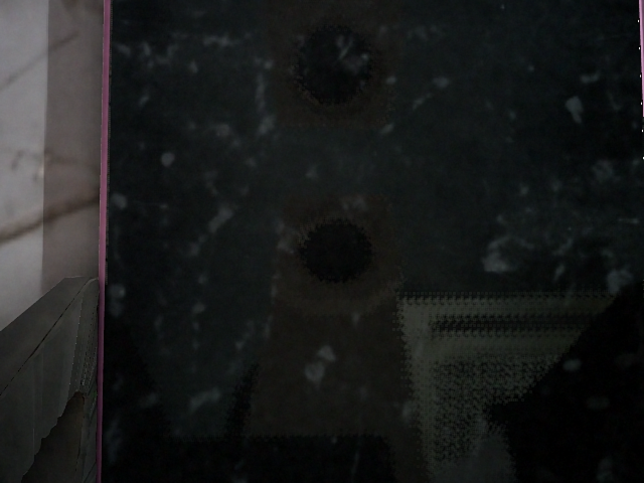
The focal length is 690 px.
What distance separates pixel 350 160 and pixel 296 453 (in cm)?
3.8

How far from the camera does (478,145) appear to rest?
0.293 feet

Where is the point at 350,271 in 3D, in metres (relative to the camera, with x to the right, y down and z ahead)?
(0.004, 0.004, 0.088)

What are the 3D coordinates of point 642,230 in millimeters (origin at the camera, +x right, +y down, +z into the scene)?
(41, -1, 89)

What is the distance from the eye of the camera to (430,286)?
88 mm

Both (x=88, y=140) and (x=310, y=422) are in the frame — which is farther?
(x=88, y=140)

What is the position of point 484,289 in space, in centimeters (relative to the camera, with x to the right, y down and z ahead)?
(2.1, 0.6, 8.8)

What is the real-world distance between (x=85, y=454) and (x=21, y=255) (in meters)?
0.041

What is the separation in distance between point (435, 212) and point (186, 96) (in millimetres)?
35

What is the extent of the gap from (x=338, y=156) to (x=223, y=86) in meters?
0.017

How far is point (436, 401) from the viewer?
87 millimetres

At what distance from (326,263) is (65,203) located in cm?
4.8

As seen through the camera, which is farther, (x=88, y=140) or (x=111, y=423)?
(x=88, y=140)

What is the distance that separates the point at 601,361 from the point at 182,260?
55 millimetres

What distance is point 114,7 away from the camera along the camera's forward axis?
0.294 feet

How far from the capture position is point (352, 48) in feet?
0.295

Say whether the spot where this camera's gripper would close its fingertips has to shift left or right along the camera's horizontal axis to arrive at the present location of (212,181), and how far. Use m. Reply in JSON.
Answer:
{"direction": "left", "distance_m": 0.021}

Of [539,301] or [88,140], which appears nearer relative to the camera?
[539,301]

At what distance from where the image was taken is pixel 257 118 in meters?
0.089

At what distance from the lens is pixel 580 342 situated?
0.288 feet

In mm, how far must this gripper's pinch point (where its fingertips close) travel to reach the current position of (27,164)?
62

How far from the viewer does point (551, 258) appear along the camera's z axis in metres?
0.088

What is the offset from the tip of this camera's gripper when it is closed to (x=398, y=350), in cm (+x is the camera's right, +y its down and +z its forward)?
(0.2, 0.4, -0.5)

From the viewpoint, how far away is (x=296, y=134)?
0.291 feet

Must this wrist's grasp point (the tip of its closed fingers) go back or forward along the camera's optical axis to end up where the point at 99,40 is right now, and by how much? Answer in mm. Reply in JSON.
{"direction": "forward", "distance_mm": 21}
